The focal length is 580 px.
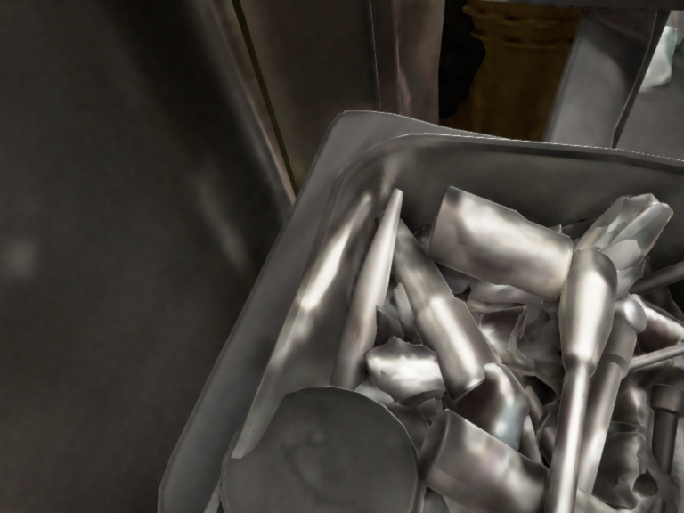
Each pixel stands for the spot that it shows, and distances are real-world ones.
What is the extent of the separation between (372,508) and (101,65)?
170 mm

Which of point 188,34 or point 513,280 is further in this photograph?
point 188,34

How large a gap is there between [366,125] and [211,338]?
15.4cm

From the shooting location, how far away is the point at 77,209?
21.2 centimetres

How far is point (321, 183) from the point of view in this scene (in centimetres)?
22.6

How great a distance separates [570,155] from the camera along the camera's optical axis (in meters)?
0.15

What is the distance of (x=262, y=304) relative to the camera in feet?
0.66

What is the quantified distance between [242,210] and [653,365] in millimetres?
211

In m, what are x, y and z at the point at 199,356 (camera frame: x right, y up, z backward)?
(-0.078, -0.054, -0.318)

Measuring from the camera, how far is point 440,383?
14.2cm

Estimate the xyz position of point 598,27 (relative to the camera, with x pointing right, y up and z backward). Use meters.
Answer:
(0.142, 0.127, -0.323)

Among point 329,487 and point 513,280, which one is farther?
point 513,280

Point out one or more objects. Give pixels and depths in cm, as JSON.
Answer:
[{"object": "thin metallic rod", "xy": [668, 354], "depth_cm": 15.0}, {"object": "bolt", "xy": [664, 440], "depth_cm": 15.0}, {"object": "short metal cylinder", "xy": [500, 253], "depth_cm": 15.1}]

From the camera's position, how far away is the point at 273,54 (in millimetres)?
247

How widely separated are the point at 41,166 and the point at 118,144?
3.3 cm

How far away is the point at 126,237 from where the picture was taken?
23.9cm

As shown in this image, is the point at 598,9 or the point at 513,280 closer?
the point at 513,280

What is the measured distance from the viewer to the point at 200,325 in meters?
0.31
